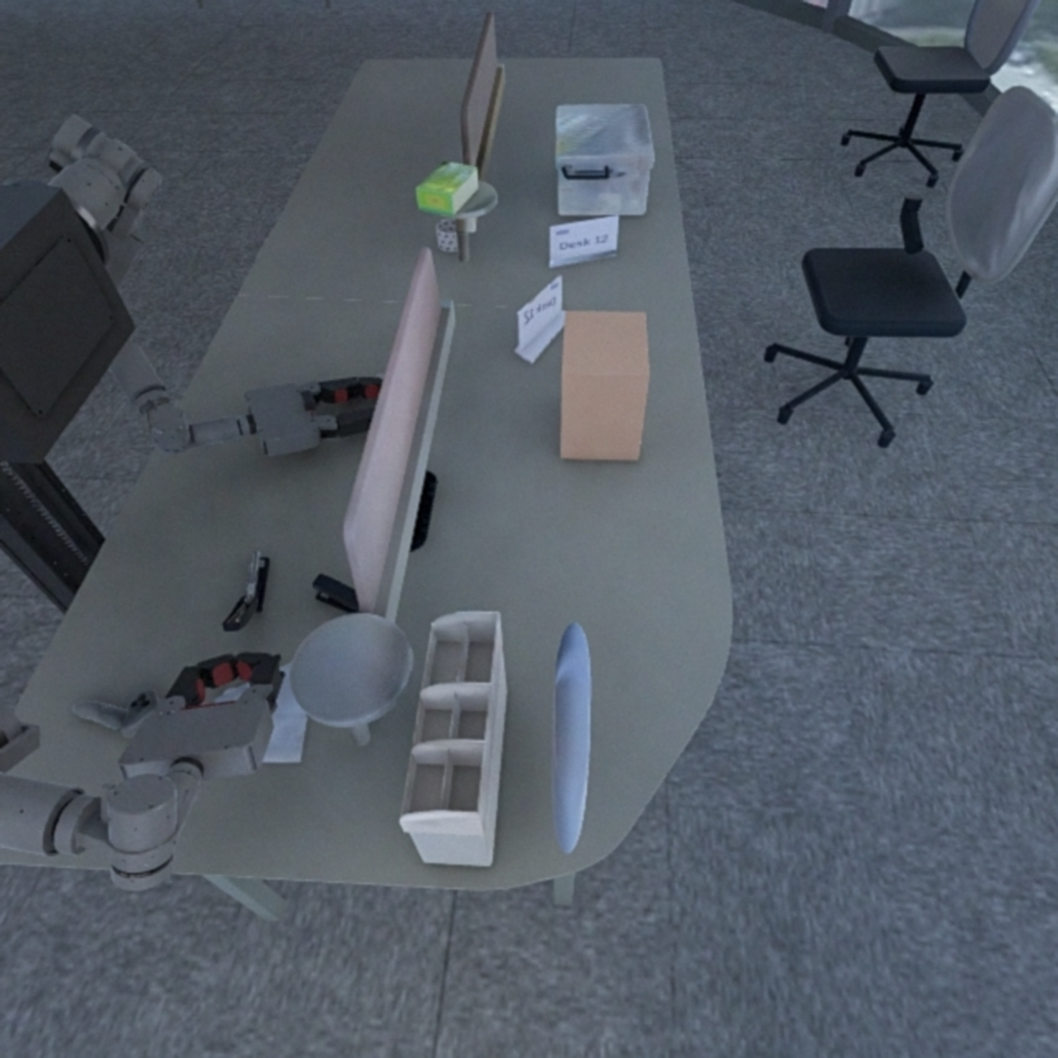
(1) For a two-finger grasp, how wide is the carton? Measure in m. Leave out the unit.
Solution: 0.16
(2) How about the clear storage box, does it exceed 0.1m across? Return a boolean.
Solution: true
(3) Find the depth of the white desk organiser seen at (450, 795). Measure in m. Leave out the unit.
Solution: 0.98
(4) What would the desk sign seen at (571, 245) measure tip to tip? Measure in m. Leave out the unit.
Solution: 0.19
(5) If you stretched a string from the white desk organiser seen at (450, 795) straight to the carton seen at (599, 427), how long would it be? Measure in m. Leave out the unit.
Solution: 0.80
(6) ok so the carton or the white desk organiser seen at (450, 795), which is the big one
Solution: white desk organiser
